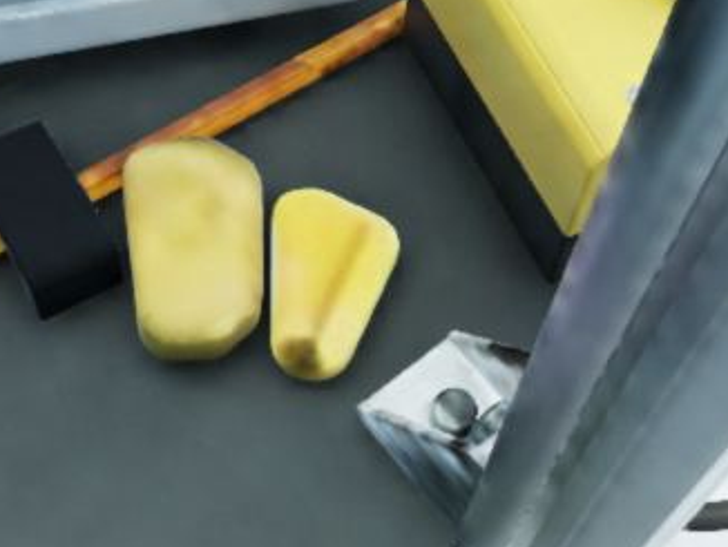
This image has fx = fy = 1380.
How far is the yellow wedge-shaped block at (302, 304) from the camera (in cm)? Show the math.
Real size ≈ 3.6 cm
Edge pixels: (277, 360), (349, 203)
Size in the image = sqrt((349 - 277)^2 + (360 - 203)^2) = 173 px
Distance = focal length * real size / size in the image = 1380 * 3.6 / 173 = 28.7 cm
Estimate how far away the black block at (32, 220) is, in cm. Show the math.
Real size ≈ 1.8 cm
Edge pixels: (0, 240), (84, 191)
Size in the image = sqrt((84 - 0)^2 + (240 - 191)^2) = 97 px
Distance = focal length * real size / size in the image = 1380 * 1.8 / 97 = 25.6 cm
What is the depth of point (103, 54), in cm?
30.7
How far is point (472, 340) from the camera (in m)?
0.268
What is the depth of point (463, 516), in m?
0.251
